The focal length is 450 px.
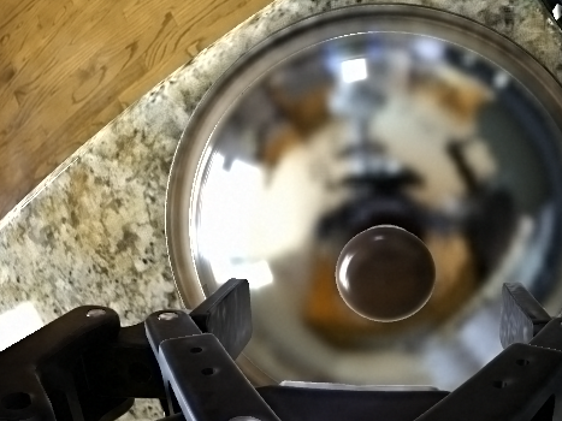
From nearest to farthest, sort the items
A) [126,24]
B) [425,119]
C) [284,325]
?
[425,119], [284,325], [126,24]

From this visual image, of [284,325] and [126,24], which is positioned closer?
[284,325]

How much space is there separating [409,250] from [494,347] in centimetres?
9.7

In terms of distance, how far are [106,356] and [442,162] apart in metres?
0.164

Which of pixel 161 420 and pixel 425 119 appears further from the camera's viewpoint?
pixel 425 119

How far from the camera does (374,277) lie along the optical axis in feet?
0.590

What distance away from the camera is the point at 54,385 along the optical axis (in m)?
0.085

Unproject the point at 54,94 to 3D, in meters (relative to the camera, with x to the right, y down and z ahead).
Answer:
(-0.776, -0.339, 1.378)

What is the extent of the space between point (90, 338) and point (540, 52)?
0.249m

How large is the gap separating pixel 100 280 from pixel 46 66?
53.72 inches

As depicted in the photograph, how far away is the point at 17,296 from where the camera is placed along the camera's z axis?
335mm

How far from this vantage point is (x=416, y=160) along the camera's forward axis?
204 millimetres

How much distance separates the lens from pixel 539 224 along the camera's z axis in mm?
206

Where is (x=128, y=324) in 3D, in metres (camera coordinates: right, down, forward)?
(-0.109, 0.082, 0.307)

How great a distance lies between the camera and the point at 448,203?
202mm

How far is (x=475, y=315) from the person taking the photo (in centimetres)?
21.1

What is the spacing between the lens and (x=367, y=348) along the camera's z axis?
0.225m

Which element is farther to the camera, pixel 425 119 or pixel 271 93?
pixel 271 93

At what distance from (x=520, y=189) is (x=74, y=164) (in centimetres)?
28.1

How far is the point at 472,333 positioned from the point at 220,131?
175 millimetres

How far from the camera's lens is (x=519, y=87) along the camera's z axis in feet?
0.709

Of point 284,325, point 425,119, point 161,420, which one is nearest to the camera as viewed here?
point 161,420

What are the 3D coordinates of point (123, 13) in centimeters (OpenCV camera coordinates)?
(-51.7, -57.0, 127.1)
